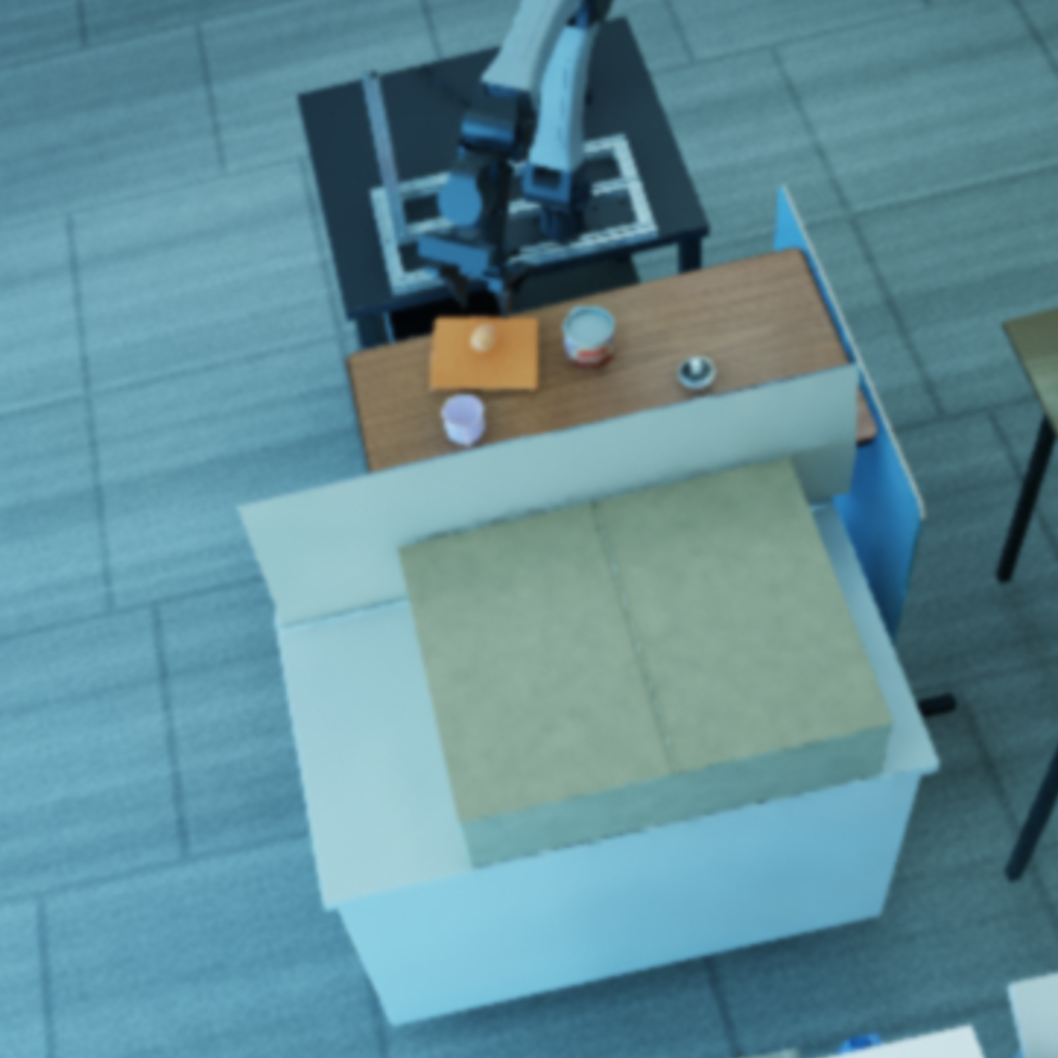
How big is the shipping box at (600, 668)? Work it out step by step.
Physical size ≈ 49.9 cm
Endpoints: (433, 707), (850, 611)
Size in the image = √((850 − 433)² + (707 − 611)²) = 428 px
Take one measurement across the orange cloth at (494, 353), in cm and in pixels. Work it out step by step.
Physical size ≈ 14.6 cm
Endpoints: (429, 353), (537, 353)
Size in the image = 537 − 429 = 108 px
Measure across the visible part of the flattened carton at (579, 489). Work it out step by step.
Physical size ≈ 75.3 cm
Endpoints: (260, 563), (856, 425)
Size in the image = √((856 − 260)² + (563 − 425)²) = 612 px
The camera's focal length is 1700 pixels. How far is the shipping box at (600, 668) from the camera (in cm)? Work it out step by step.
Depth = focal length × physical size / size in the image = 1700 × 49.9 / 428 = 198.2 cm
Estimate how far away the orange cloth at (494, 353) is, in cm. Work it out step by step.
Depth = focal length × physical size / size in the image = 1700 × 14.6 / 108 = 229.8 cm
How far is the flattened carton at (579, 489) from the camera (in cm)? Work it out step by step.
Depth = focal length × physical size / size in the image = 1700 × 75.3 / 612 = 209.2 cm
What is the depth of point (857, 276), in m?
3.157
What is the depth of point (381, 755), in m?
2.115
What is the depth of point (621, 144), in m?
2.470
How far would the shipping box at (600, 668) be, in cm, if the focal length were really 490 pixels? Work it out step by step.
Depth = focal length × physical size / size in the image = 490 × 49.9 / 428 = 57.1 cm
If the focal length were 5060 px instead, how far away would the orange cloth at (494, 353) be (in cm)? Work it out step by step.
Depth = focal length × physical size / size in the image = 5060 × 14.6 / 108 = 684.0 cm
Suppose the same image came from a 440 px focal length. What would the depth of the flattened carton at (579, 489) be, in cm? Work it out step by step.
Depth = focal length × physical size / size in the image = 440 × 75.3 / 612 = 54.1 cm
